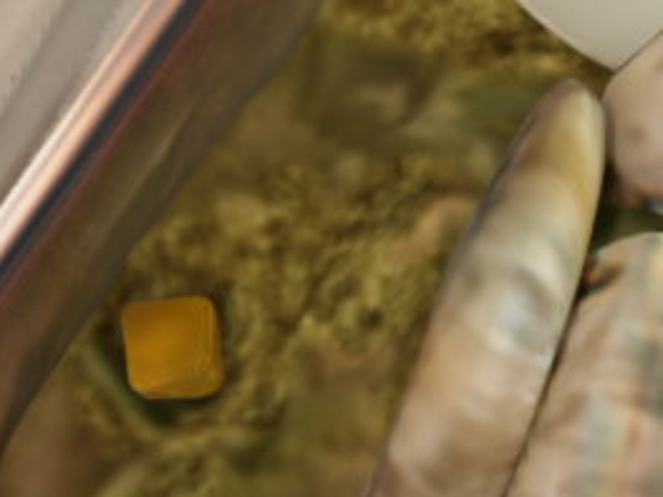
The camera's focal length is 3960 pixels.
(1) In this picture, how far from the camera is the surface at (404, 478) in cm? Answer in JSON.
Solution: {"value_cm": 81.3}
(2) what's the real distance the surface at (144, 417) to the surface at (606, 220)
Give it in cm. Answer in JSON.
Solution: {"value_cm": 12.2}
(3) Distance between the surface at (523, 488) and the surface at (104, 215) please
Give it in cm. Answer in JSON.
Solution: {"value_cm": 11.6}
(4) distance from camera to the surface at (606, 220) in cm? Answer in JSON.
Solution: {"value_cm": 82.3}
